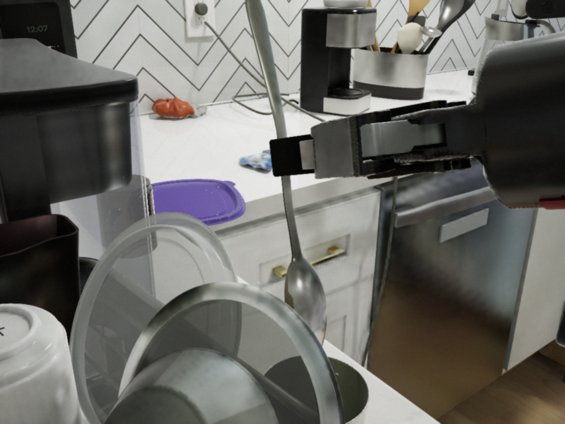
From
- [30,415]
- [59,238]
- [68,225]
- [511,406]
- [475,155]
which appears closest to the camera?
[475,155]

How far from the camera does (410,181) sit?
1168 mm

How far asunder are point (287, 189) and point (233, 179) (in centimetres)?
66.8

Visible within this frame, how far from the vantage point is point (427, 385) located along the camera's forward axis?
1.480 meters

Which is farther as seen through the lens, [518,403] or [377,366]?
[518,403]

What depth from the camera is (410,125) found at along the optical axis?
0.792 ft

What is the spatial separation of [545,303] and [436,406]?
516 mm

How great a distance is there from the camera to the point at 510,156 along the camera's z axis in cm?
22.9

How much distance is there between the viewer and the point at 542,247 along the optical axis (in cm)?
162.5

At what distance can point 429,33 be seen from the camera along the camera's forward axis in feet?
5.026

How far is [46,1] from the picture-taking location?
33.22 inches

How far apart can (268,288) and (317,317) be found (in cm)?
68.6

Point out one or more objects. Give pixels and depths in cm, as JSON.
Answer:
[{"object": "blue wrapper", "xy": [261, 157], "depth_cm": 107.4}, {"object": "steel spoon", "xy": [313, 298], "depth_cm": 33.4}, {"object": "utensil holder", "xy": [408, 78], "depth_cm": 159.7}]

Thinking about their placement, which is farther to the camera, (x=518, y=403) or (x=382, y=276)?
(x=518, y=403)

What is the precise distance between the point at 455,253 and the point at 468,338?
1.019 ft

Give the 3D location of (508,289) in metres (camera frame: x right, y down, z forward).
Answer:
(0.628, 0.214, 1.585)

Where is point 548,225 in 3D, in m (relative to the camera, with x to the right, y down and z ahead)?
(0.750, 0.038, 1.606)

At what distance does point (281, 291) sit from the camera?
1.038 metres
